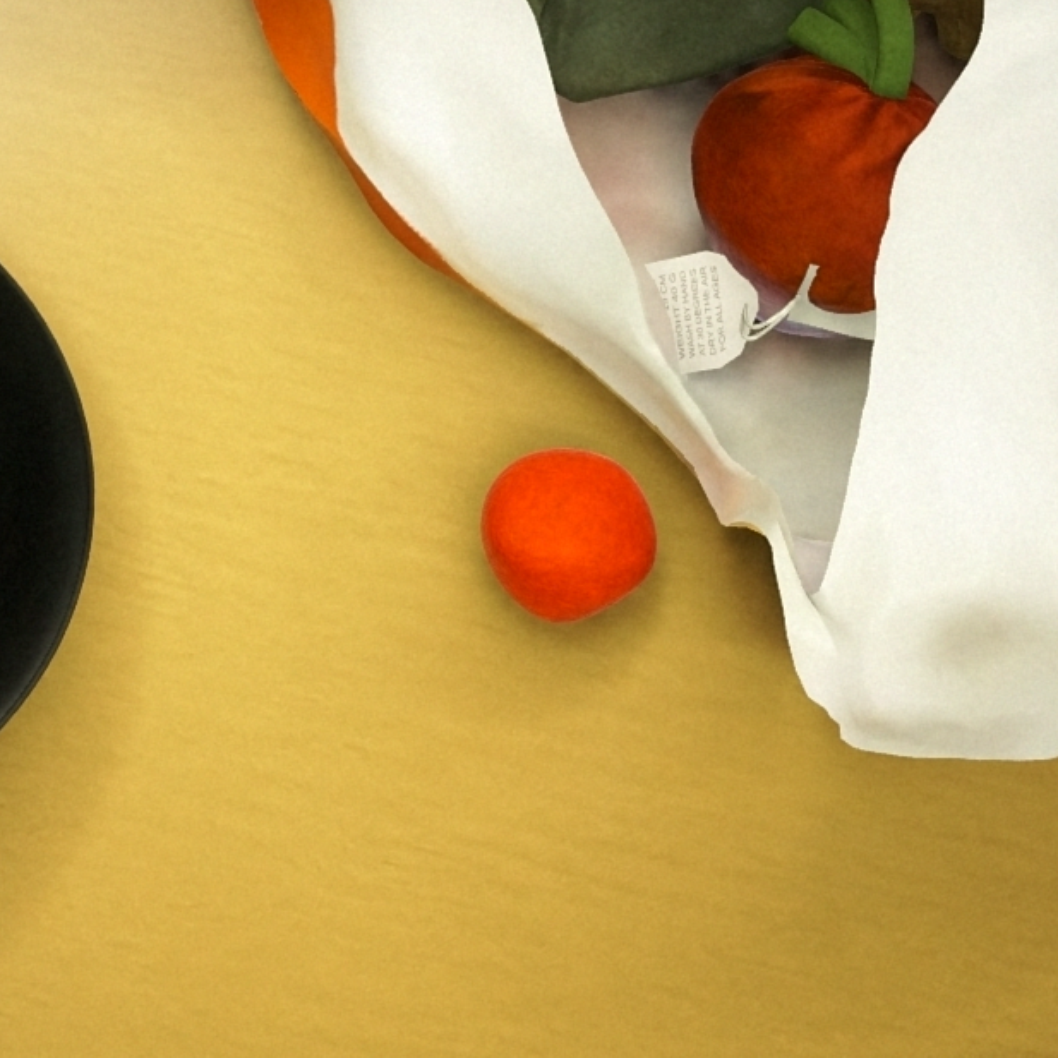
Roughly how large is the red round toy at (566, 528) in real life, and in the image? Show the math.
Physical size ≈ 4.4 cm
Edges: (529, 454), (606, 608)
Apparent size = √((606 − 529)² + (608 − 454)²) = 172 px
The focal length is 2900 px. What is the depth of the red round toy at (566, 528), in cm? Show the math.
Distance from the camera = focal length × physical size ÷ apparent size = 2900 × 4.4 ÷ 172 = 74.2 cm
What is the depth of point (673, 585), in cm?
78.1
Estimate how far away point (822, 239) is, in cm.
74.7
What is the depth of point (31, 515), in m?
0.72
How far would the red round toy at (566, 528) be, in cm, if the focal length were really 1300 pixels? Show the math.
Distance from the camera = focal length × physical size ÷ apparent size = 1300 × 4.4 ÷ 172 = 33.3 cm
